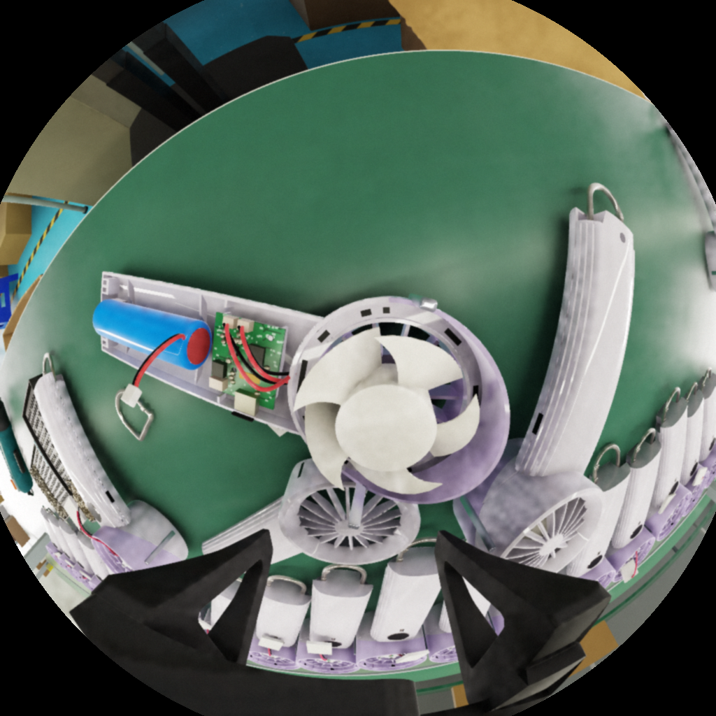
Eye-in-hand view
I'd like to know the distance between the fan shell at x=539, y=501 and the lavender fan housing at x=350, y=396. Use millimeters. 81 millimeters
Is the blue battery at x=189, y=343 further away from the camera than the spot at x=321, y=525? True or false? False
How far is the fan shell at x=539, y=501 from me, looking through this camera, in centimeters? 7.3 centimeters
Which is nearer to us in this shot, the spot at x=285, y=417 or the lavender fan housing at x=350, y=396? The lavender fan housing at x=350, y=396
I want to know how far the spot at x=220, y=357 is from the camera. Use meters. 0.088 meters
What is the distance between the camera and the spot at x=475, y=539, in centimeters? 9.0 centimeters
